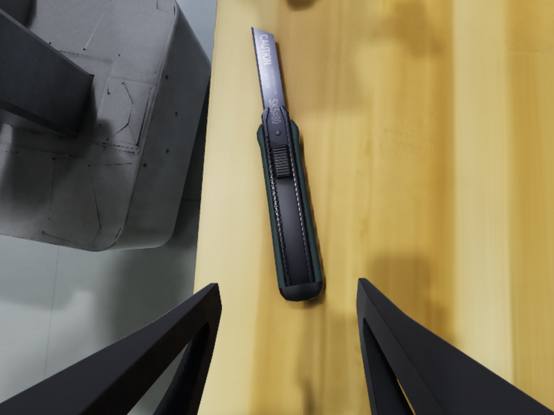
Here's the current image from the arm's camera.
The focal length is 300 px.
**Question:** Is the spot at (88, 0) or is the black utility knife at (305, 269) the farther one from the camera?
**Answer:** spot at (88, 0)

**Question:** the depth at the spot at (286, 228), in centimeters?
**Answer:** 23.7

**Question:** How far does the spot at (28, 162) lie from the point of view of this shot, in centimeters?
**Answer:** 58.0

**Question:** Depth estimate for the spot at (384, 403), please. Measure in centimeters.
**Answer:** 8.7

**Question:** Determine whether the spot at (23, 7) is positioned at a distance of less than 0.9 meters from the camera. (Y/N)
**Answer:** Y

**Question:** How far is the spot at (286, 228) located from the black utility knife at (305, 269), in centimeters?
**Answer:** 3.6

